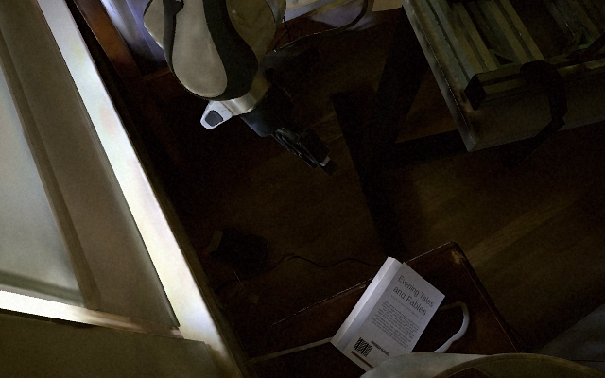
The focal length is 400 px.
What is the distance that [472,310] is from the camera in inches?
30.75

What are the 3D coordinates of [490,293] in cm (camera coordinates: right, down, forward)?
(60.9, 33.9, 130.6)

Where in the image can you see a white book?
(371, 320)

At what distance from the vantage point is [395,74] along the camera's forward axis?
0.89 m

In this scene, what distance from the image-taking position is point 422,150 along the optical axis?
51.93 inches

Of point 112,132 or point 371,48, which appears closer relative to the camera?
point 112,132

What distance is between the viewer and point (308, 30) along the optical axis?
1.07 m

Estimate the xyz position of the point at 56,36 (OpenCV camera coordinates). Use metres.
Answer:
(-0.486, -0.301, 0.795)

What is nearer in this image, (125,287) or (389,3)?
(125,287)

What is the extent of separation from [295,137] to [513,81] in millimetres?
322

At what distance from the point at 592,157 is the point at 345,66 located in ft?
3.26

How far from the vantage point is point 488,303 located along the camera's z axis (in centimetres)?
78.8

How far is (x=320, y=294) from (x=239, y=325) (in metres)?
0.27

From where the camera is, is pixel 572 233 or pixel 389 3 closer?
pixel 389 3

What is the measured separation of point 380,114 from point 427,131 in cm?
55.9

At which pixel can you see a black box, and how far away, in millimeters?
(248, 251), 1308 millimeters

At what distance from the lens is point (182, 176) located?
1.35 m

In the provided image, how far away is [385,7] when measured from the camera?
3.701 feet

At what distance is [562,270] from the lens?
134.1 centimetres
